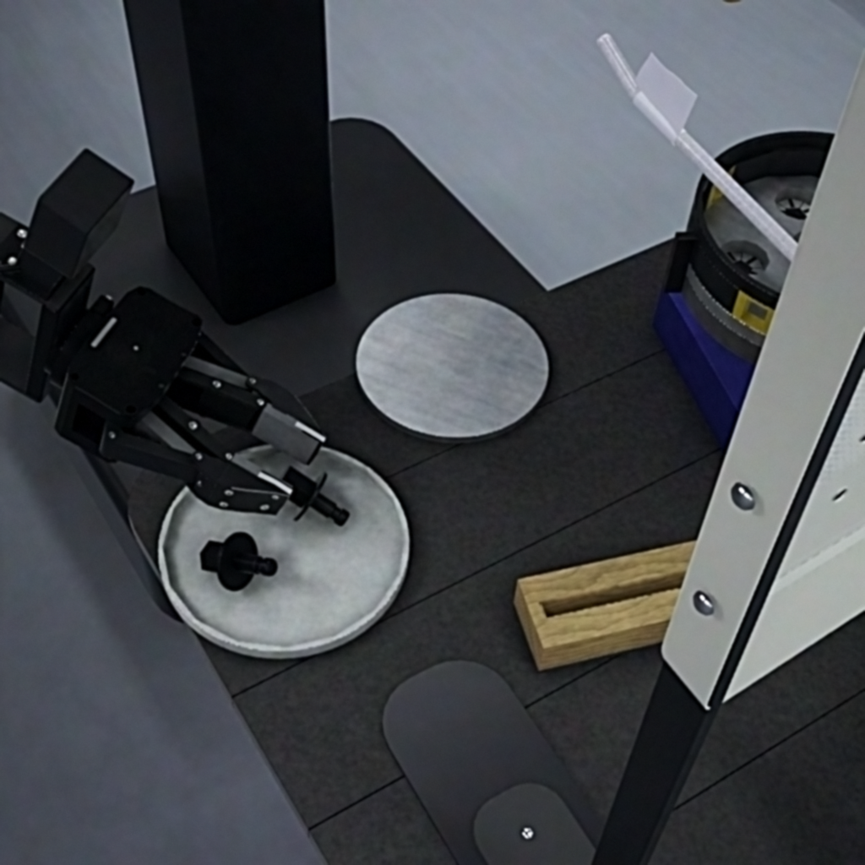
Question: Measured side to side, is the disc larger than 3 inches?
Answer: Yes.

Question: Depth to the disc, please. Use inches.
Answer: Roughly 31.5 inches.

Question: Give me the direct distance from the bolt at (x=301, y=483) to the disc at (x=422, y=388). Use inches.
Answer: Roughly 4.7 inches.

